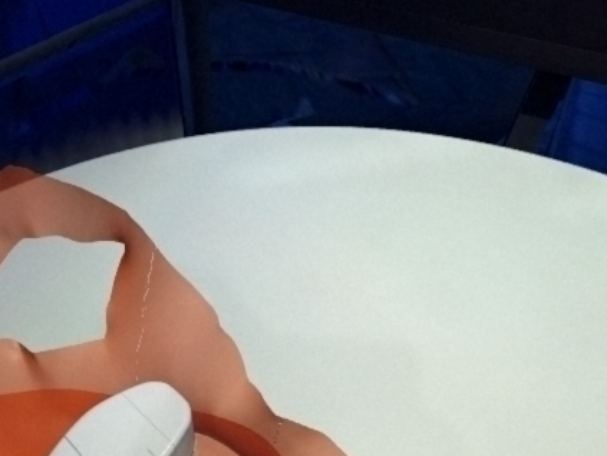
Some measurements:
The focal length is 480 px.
Operator: Tell me the distance from the viewpoint to pixel x=524, y=240. A rough figure will do.
Robot: ~41 centimeters
Operator: Is pixel x=597, y=436 more remote from the camera than pixel x=198, y=270?
Robot: No
Operator: Find the depth of pixel x=256, y=172. A rough figure will do.
Robot: ~45 centimeters
Operator: Estimate the distance from the camera to pixel x=71, y=250. A rough figure will do.
Robot: ~35 centimeters
Operator: Pixel x=551, y=420 is how far from the camera? A rough figure will do.
Robot: ~29 centimeters
Operator: In the actual world, pixel x=267, y=296 is how far from pixel x=597, y=436? A rough figure will do.
Robot: ~22 centimeters
Operator: quick q: pixel x=267, y=296 under 20 centimeters from the cam?
Robot: No
